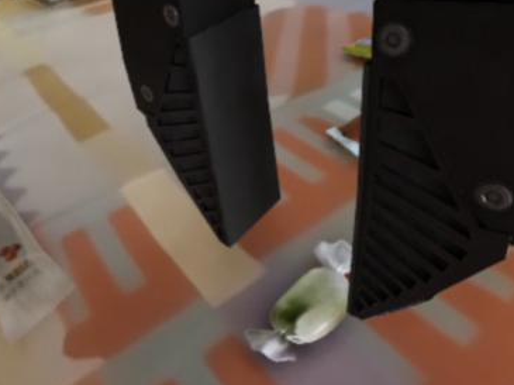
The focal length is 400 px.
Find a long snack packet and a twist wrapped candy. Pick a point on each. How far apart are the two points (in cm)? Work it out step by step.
Long snack packet: pixel (2, 250), depth ≈ 16.2 cm
Twist wrapped candy: pixel (310, 315), depth ≈ 12.5 cm
Gap in the image plane ≈ 11.8 cm
Depth gap = 16.2 − 12.5 = 3.7 cm
Total distance = √(gap in the image plane² + depth gap²) = √(11.8² + 3.7²) = 12.4 cm
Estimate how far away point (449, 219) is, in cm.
6.8
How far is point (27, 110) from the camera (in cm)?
31.8
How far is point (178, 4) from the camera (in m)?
0.082
